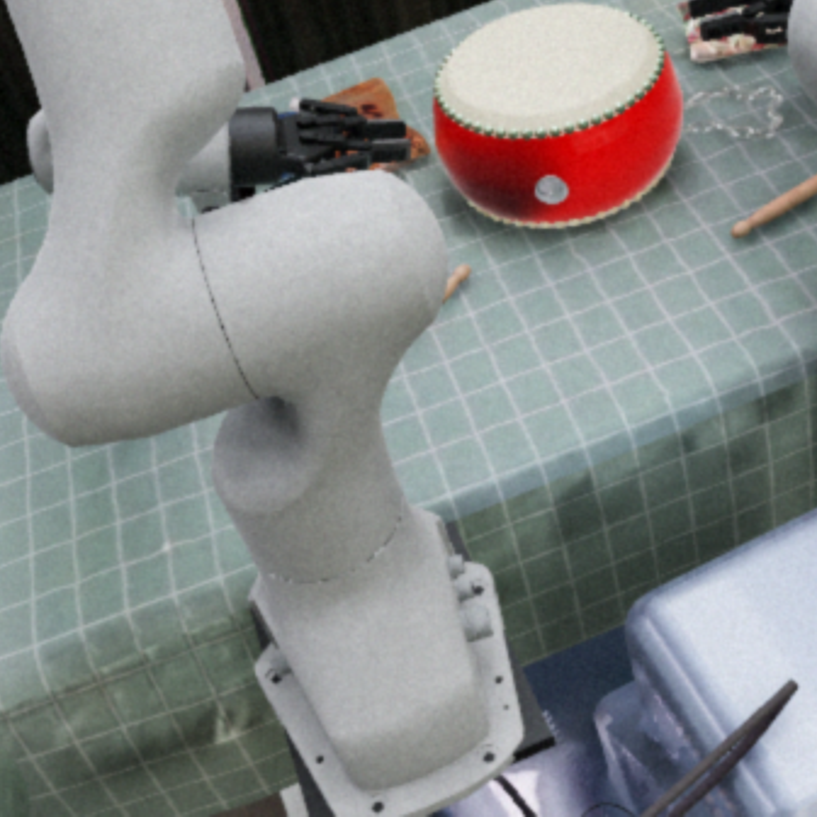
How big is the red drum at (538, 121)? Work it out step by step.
Physical size: about 23.2 cm
Edges: (439, 155), (675, 76)
Apparent size = sqrt((675 - 439)^2 + (155 - 76)^2) = 249 px
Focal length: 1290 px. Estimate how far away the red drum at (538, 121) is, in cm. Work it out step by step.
Distance from the camera = focal length * physical size / apparent size = 1290 * 23.2 / 249 = 120.2 cm
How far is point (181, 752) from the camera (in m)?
1.079
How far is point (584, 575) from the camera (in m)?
1.132
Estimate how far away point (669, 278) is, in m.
1.165
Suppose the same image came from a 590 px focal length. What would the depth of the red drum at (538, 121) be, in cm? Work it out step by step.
Distance from the camera = focal length * physical size / apparent size = 590 * 23.2 / 249 = 55.0 cm
